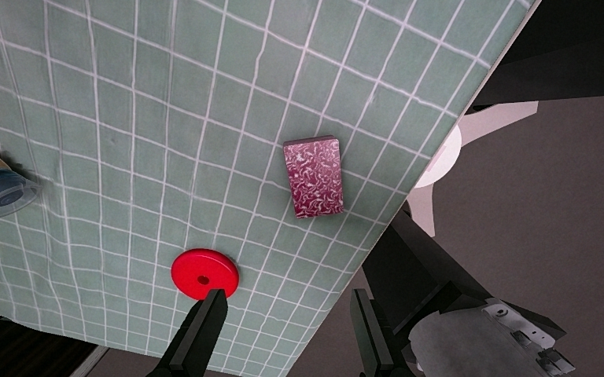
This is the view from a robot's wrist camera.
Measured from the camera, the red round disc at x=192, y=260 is 24.9 cm away.
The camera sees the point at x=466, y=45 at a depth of 16.6 cm.
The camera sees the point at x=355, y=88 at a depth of 18.3 cm.
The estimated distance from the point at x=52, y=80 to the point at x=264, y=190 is 23.8 cm.
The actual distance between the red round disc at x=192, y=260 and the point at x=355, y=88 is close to 29.6 cm.
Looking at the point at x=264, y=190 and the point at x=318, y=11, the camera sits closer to the point at x=318, y=11.
